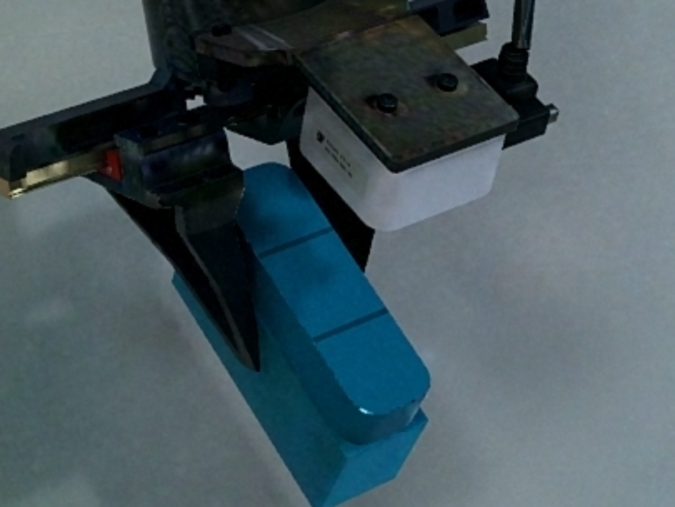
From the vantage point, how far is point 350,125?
49.7cm

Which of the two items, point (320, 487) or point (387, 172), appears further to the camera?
point (320, 487)

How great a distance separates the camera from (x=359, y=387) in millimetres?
560

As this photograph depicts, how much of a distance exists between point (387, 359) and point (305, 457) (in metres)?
0.046

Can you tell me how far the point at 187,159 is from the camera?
53.9 cm

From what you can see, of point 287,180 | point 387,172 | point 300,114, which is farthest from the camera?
point 287,180

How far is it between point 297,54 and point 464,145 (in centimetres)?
5.2

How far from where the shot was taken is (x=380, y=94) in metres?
0.504

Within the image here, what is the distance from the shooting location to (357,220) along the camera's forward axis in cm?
59.4

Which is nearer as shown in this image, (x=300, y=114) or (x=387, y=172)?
(x=387, y=172)

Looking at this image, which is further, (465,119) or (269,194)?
(269,194)

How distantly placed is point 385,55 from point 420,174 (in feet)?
0.128

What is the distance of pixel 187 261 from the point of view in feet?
1.943

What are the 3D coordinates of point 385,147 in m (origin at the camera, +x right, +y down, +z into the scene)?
(0.012, -0.027, 0.489)

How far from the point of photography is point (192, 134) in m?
0.539

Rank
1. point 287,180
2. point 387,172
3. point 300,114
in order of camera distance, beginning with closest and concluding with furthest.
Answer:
point 387,172 < point 300,114 < point 287,180

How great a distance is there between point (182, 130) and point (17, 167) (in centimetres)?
4.7

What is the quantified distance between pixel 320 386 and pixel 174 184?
0.258ft

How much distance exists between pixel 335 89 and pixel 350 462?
5.01 inches

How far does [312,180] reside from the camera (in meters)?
0.608

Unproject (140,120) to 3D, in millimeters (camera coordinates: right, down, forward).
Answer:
(-57, -38, 555)

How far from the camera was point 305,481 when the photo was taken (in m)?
0.597

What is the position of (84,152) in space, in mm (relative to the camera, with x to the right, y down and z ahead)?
(-72, -29, 544)
